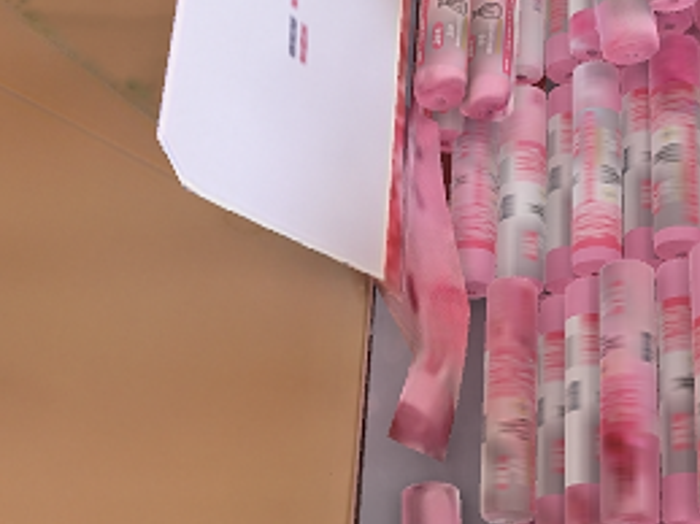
From the lens, the pink wrapping near (433, 295) is about 63.0 centimeters away.
From the lens, point (695, 201) is about 59.0 centimeters away.
From the lens, point (620, 71) is about 68.7 centimeters away.
From the lens, point (436, 225) is about 64.8 centimeters away.
From the lens, point (206, 63) is about 58.3 centimeters away.
From the lens, point (531, 401) is about 59.2 centimeters away.
Point (625, 168) and the pink wrapping near (433, 295) are 11.8 centimeters apart.
